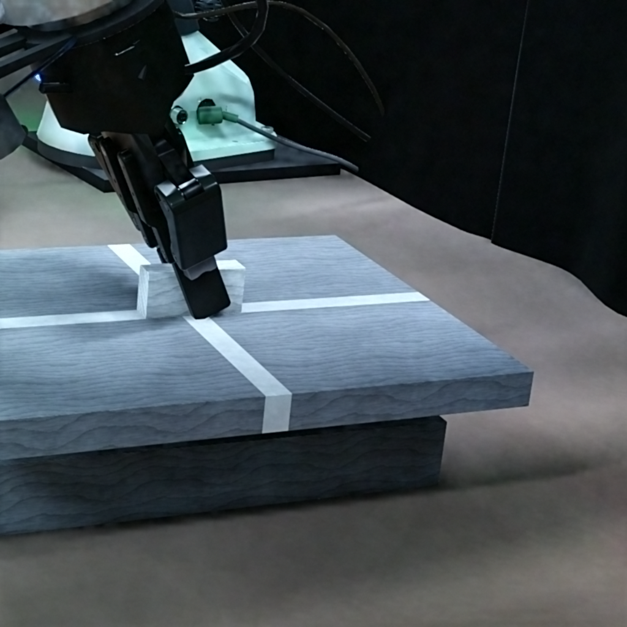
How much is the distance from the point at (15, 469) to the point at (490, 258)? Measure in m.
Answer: 0.63 m
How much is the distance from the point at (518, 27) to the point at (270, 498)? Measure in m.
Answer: 0.60 m
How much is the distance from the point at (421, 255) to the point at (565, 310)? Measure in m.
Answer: 0.15 m
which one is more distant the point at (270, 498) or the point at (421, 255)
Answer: the point at (421, 255)
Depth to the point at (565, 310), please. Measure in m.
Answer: 1.22 m
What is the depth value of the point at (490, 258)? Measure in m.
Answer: 1.33 m
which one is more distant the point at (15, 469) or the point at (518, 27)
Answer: the point at (518, 27)
